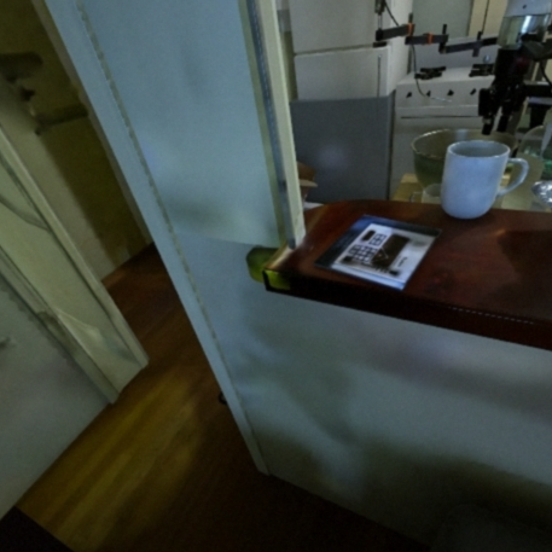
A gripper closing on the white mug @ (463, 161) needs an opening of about 11.8 centimetres.
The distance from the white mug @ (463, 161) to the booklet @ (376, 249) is 17.2 centimetres.
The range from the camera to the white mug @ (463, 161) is 46.7 centimetres.
